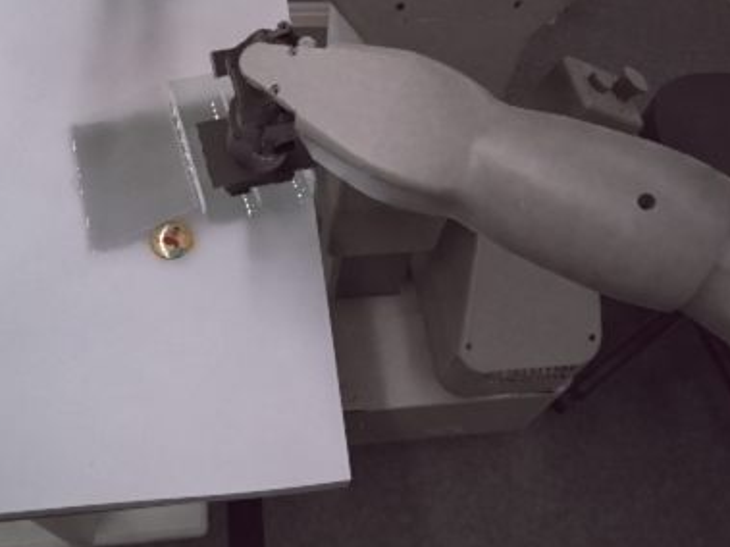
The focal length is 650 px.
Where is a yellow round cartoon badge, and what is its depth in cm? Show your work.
Position in the image: (178, 235)
Opposite edges: (150, 240), (192, 240)
Size in pixels = 192 - 150 = 42 px
Physical size: about 4.3 cm
Distance = focal length * physical size / size in pixels = 650 * 4.3 / 42 = 66.5 cm
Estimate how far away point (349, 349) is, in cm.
102.5
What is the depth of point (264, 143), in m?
0.511
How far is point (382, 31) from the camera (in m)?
0.577
